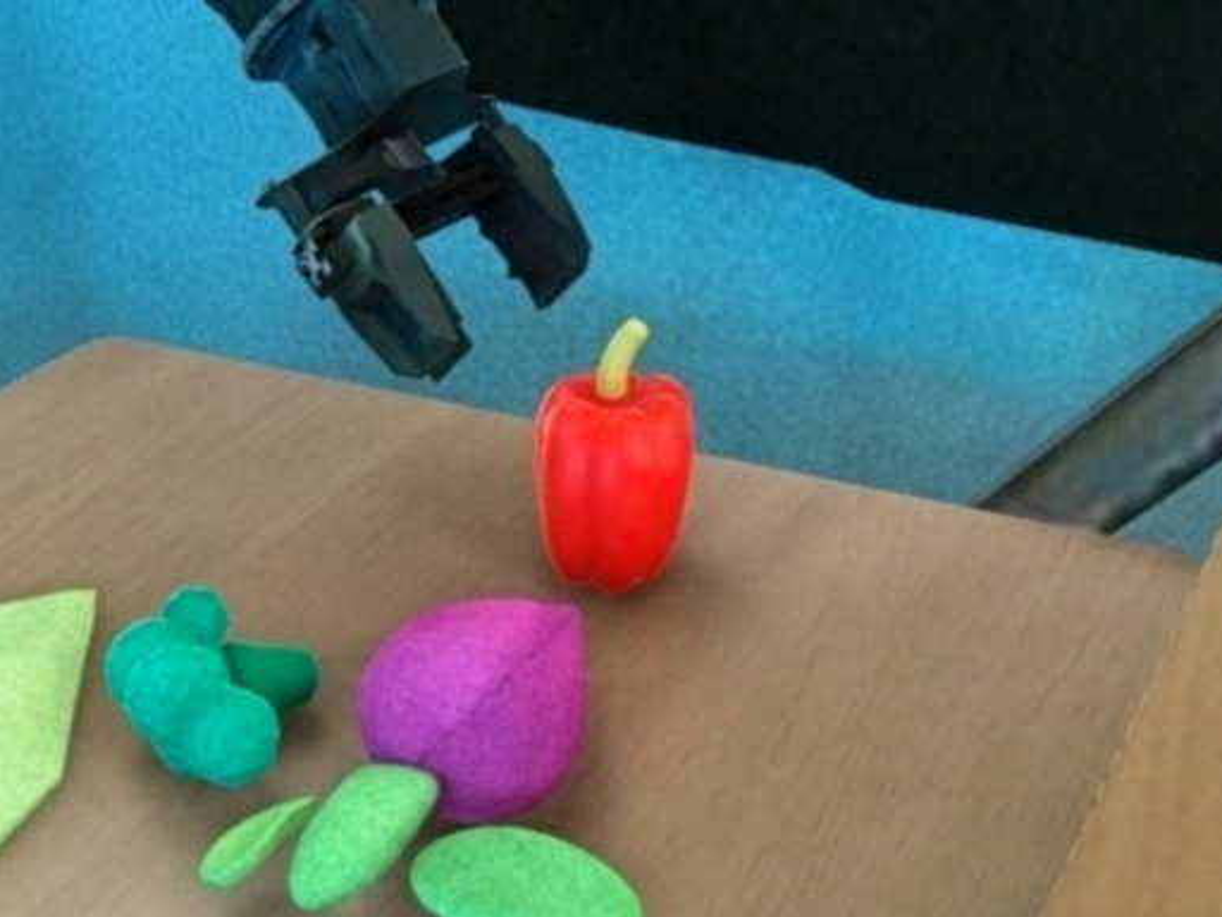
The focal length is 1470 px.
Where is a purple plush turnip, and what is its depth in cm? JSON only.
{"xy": [466, 751], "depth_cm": 32.4}
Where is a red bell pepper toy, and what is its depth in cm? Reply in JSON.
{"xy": [633, 483], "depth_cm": 40.4}
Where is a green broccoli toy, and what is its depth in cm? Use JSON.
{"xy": [215, 724], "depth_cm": 34.5}
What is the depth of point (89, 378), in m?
0.593
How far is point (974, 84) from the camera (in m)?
0.556
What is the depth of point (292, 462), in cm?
51.5
